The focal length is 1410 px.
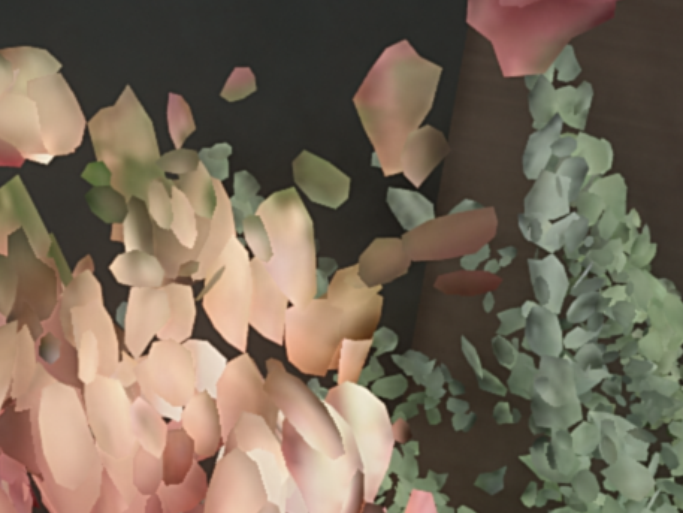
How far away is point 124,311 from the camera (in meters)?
0.263

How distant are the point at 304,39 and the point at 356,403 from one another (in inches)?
7.50

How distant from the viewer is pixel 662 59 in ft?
1.075

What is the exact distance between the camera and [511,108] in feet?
1.058

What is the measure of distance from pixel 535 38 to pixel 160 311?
6.8 centimetres

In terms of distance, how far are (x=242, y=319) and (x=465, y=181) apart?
20.0 centimetres

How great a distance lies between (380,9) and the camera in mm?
321

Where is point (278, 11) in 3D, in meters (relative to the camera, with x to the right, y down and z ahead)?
(-0.014, -0.056, 0.319)

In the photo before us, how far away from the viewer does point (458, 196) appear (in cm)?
31.8

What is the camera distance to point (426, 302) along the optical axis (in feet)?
1.029

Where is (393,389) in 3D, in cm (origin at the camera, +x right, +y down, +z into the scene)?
(0.9, 2.4, 25.8)

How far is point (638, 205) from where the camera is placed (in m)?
0.322

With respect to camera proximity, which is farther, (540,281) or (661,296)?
(661,296)

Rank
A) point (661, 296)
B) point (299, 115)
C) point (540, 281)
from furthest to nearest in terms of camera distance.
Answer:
point (299, 115) → point (661, 296) → point (540, 281)

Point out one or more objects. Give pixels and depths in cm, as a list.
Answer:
- green foliage (555, 394): 20.8 cm

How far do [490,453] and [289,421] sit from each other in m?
0.194

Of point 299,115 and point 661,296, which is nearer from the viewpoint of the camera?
point 661,296

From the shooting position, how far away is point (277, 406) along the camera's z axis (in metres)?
0.122
